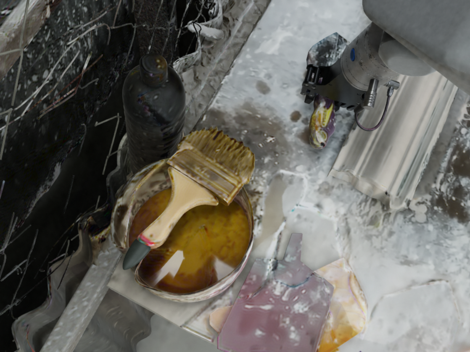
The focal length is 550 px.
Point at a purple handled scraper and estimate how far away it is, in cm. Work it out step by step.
Location: (320, 129)
Edges: (309, 120), (335, 125)
Apparent span = √((335 - 309)² + (125 - 120)²) = 26 px
Real span ≈ 3.4 cm
Distance from the camera = focal length · real span / apparent span = 550 · 3.4 / 26 = 71.9 cm
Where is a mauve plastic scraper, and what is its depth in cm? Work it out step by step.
Location: (297, 310)
Edges: (242, 286), (327, 314)
Apparent span = √((327 - 242)² + (314 - 286)²) = 89 px
Real span ≈ 10.7 cm
Distance from the camera = focal length · real span / apparent span = 550 · 10.7 / 89 = 66.1 cm
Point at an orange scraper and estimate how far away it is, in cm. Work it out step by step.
Location: (338, 273)
Edges: (339, 346), (340, 258)
Apparent span = √((340 - 339)² + (346 - 258)²) = 88 px
Real span ≈ 10.6 cm
Distance from the camera = focal length · real span / apparent span = 550 · 10.6 / 88 = 66.2 cm
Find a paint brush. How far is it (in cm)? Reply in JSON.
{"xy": [220, 172], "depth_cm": 62.6}
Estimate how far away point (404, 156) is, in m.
0.725
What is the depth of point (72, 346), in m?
0.713
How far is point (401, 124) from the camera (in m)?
0.734
